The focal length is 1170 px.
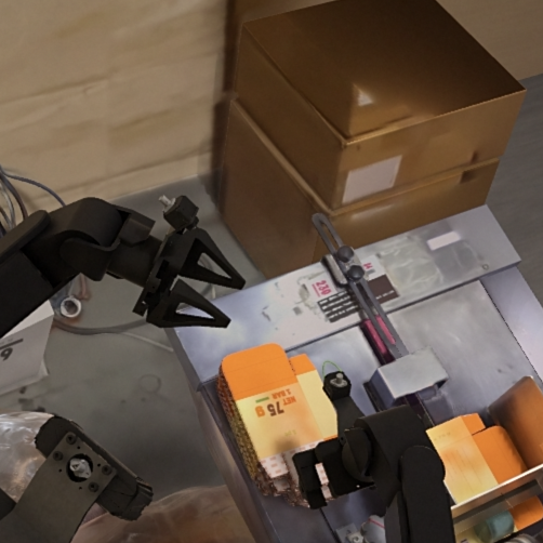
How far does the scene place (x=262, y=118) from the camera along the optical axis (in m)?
2.634

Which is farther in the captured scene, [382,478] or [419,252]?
[419,252]

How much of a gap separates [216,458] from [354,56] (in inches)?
44.15

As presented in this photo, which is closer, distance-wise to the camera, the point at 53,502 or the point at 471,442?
the point at 53,502

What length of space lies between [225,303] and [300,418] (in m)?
0.213

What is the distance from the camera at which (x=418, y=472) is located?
3.961ft

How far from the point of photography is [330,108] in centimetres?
242.0

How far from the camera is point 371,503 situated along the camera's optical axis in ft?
5.087

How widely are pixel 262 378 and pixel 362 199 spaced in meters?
1.064

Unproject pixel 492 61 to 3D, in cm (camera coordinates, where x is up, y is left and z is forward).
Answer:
(46.9, -49.3, 259.9)

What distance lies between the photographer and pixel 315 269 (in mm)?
1687

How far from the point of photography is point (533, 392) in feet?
5.074

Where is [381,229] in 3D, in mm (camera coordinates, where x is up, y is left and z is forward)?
(94, -247, 2621)

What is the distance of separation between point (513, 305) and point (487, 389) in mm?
155

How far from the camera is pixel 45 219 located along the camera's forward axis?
4.234ft

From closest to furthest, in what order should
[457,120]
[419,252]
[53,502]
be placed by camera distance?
[53,502] < [419,252] < [457,120]

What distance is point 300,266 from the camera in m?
2.639

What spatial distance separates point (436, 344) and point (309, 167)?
888 millimetres

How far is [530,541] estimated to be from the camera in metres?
1.503

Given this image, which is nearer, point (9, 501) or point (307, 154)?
point (9, 501)

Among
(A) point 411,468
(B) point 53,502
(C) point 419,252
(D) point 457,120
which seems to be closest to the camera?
(B) point 53,502

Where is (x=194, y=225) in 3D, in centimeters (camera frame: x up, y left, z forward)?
(4.9, 8.2, 123.2)

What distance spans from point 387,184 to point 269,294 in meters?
0.942
